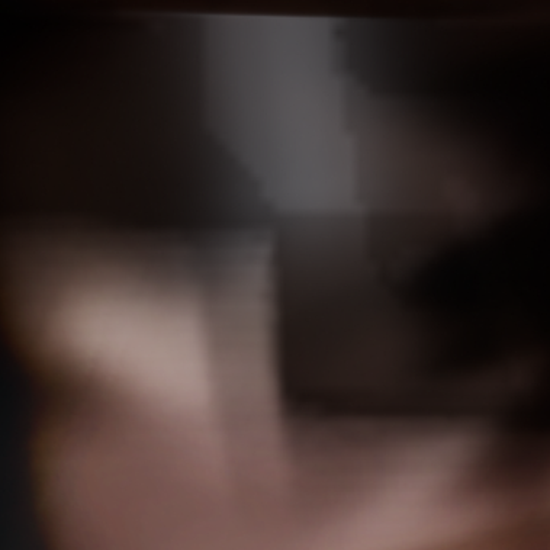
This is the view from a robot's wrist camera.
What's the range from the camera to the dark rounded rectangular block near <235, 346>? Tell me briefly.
Approximately 84 mm.

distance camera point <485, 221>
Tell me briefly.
The depth is 73 mm.

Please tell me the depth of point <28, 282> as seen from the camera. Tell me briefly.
About 80 mm from the camera.

